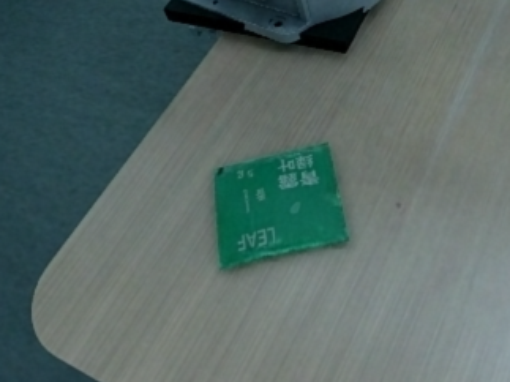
To pick up the green tea packet near (272, 220), how wide is it across?
Just about 99 mm.

Camera-to-green tea packet near (272, 220) range?
It's roughly 342 mm from the lens.

